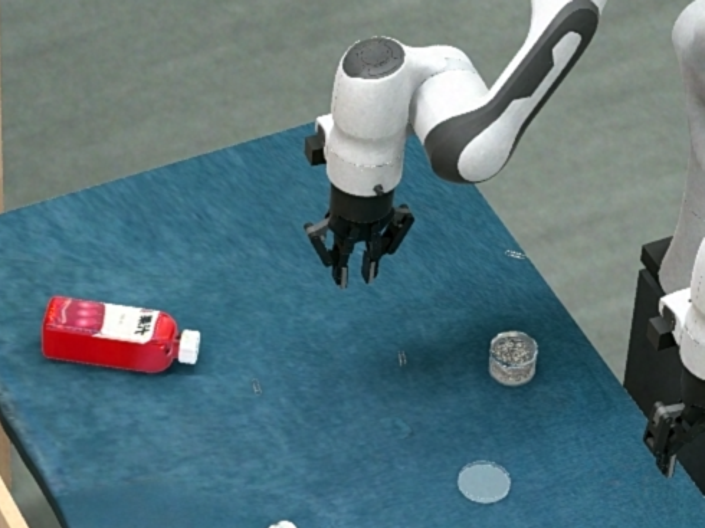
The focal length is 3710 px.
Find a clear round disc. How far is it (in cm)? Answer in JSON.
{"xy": [484, 474], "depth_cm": 444.8}
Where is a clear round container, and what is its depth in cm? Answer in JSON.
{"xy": [515, 370], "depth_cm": 453.4}
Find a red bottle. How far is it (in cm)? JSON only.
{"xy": [88, 322], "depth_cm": 452.7}
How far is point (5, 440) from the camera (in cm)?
533.6
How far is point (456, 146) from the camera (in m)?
4.165
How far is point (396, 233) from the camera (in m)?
4.387
